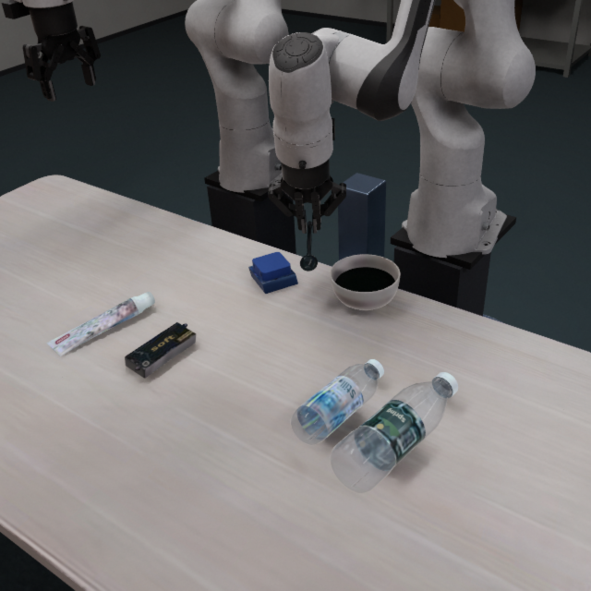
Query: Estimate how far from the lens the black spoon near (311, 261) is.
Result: Approx. 1.169 metres
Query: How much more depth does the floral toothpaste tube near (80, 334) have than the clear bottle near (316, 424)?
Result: Approx. 0.238 metres
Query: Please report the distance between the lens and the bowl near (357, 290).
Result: Approx. 1.191 metres
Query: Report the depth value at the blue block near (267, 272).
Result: Approx. 1.242 metres
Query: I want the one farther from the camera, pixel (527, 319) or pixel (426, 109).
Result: Pixel (527, 319)
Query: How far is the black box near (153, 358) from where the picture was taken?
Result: Approx. 1.088 metres
